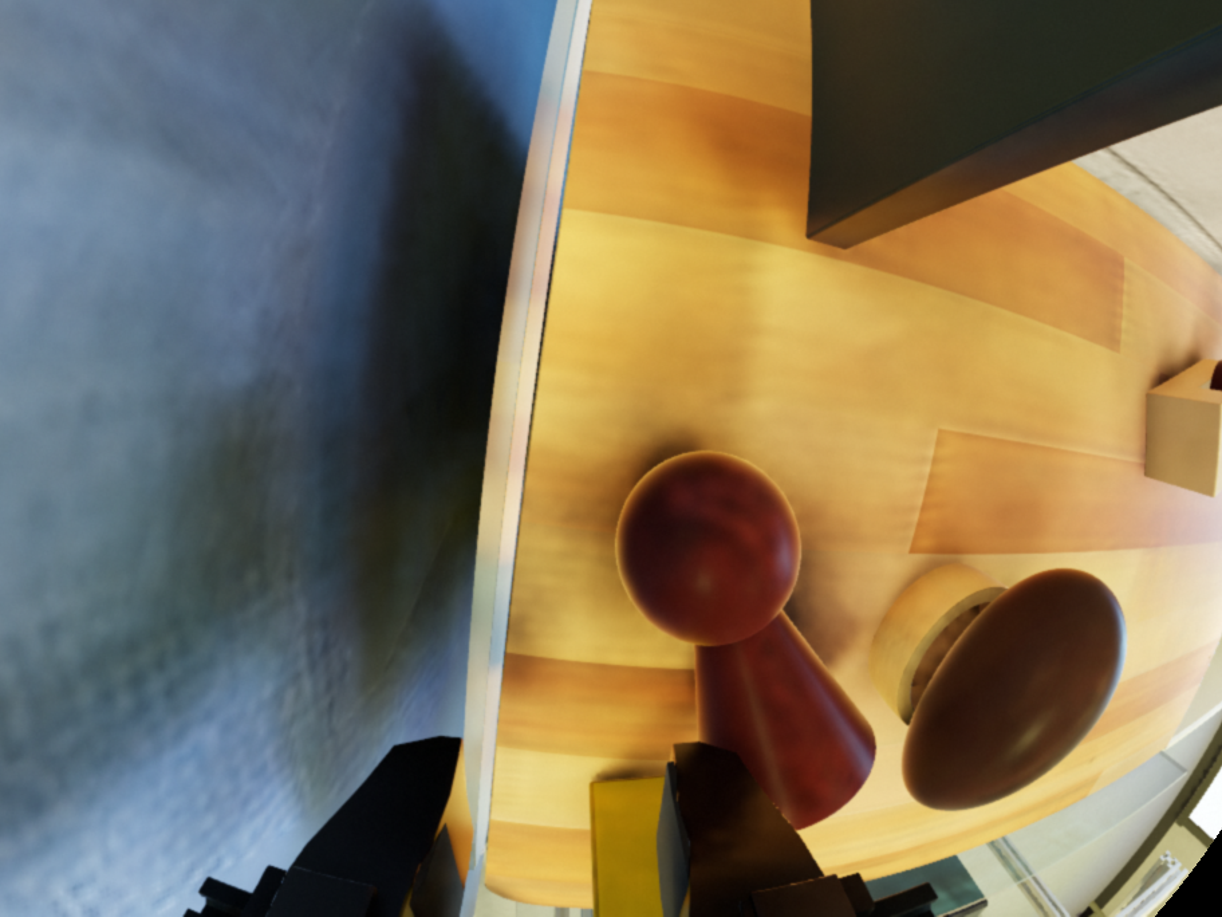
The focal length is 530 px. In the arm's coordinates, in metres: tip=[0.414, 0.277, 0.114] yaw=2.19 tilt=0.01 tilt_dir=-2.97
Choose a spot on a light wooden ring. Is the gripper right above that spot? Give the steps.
Light wooden ring: pixel (898, 632)
Going straight down, the gripper lands at: (565, 685)
Error right in the picture ~ 0.073 m
Error up in the picture ~ 0.012 m
Picture right, in the arm's axes = (cos(yaw), sin(yaw)) = (cos(2.19), sin(2.19)) = (-0.580, 0.814)
Picture up, in the arm's axes = (-sin(yaw), cos(yaw)) = (-0.814, -0.580)
Move = error right * picture right + error up * picture up = 0.073 * (-0.580, 0.814) + 0.012 * (-0.814, -0.580) = (-0.052, 0.052) m
Target = tip + move = (0.414, 0.277) + (-0.052, 0.052) = (0.362, 0.329) m
Distance to move = sqrt((-0.052)**2 + 0.052**2) = 0.074 m
Lined up (within 0.02 m)? 0.074 >= 0.02, so no
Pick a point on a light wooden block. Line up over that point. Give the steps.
Light wooden block: pixel (1169, 408)
Going straight down, the gripper lands at: (565, 685)
Error right in the picture ~ 0.180 m
Error up in the picture ~ 0.062 m
Picture right, in the arm's axes = (cos(yaw), sin(yaw)) = (cos(2.19), sin(2.19)) = (-0.580, 0.814)
Picture up, in the arm's axes = (-sin(yaw), cos(yaw)) = (-0.814, -0.580)
Move = error right * picture right + error up * picture up = 0.180 * (-0.580, 0.814) + 0.062 * (-0.814, -0.580) = (-0.155, 0.111) m
Target = tip + move = (0.414, 0.277) + (-0.155, 0.111) = (0.259, 0.388) m
Distance to move = sqrt((-0.155)**2 + 0.111**2) = 0.191 m
Lined up already (within 0.02 m)? 0.191 >= 0.02, so no
